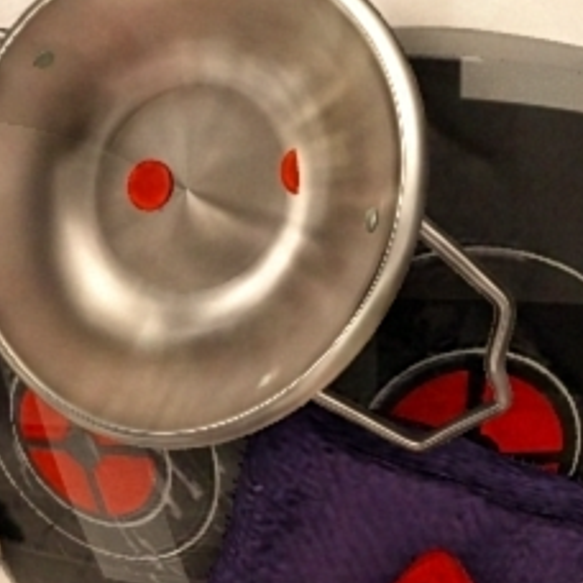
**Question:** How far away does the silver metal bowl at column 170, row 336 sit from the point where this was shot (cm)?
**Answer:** Approximately 10.6 cm.

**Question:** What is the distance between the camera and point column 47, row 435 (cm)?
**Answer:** Roughly 13.1 cm from the viewpoint.

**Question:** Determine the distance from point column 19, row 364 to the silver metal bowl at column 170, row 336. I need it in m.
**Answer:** My estimate is 0.036 m.

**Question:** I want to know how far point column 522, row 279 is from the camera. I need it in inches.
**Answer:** I'd say 3.7 in.

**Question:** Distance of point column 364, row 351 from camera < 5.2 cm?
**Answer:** no

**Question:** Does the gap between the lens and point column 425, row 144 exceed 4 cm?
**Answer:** yes

